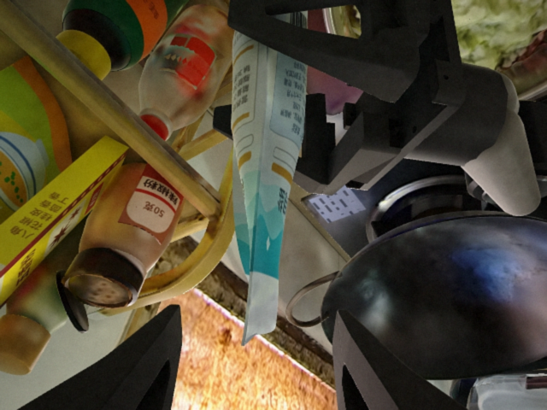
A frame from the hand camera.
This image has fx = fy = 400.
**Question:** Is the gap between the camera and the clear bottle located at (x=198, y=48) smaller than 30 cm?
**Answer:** no

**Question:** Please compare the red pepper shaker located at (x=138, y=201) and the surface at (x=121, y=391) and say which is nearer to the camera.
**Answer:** the surface at (x=121, y=391)

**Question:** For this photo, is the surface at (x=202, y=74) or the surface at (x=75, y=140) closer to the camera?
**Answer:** the surface at (x=75, y=140)

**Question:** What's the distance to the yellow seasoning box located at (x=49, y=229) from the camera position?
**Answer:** 24.8 cm

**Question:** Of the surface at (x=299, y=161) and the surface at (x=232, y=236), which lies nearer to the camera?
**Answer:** the surface at (x=299, y=161)

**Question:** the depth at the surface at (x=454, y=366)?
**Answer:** 61.9 cm

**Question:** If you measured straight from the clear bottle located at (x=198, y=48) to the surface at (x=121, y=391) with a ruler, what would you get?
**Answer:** 42.0 cm

